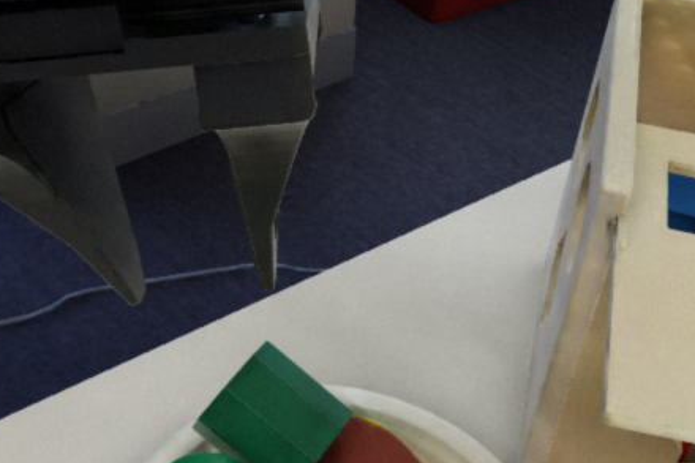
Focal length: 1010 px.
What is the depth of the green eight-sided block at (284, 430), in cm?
33.9
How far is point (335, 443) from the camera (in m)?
0.368
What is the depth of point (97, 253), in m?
0.259
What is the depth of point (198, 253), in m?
1.574
